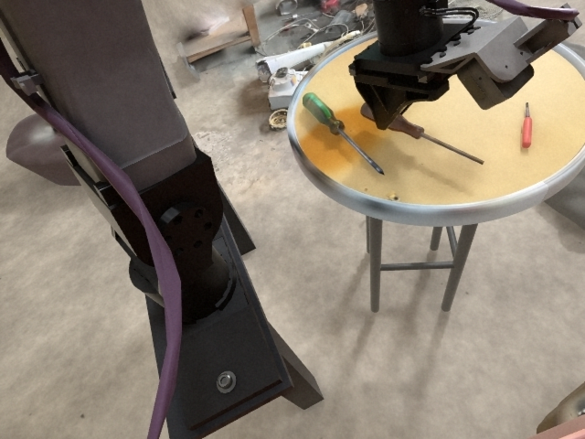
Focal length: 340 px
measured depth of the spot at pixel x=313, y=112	46.5 cm
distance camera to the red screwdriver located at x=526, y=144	37.1 cm
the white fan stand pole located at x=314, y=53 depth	147.9 cm
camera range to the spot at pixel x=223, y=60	172.1 cm
